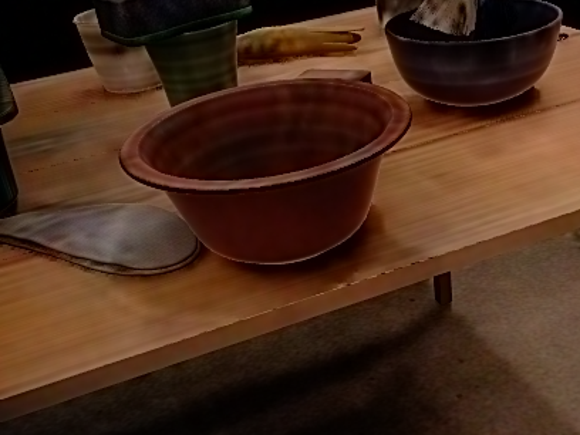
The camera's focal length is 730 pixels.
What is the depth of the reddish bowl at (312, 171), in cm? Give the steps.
Physical size: about 13.3 cm
Edges: (124, 171), (379, 171)
Size in pixels = 379 - 124 = 255 px
Depth = focal length * physical size / size in pixels = 730 * 13.3 / 255 = 38.1 cm
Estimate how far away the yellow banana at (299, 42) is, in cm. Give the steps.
Physical size: about 2.9 cm
Edges: (298, 27), (301, 55)
Size in pixels = sqrt((301 - 298)^2 + (55 - 27)^2) = 28 px
Depth = focal length * physical size / size in pixels = 730 * 2.9 / 28 = 75.6 cm
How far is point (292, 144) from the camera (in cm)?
48.2
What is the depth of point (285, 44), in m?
0.779
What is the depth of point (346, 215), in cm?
39.7
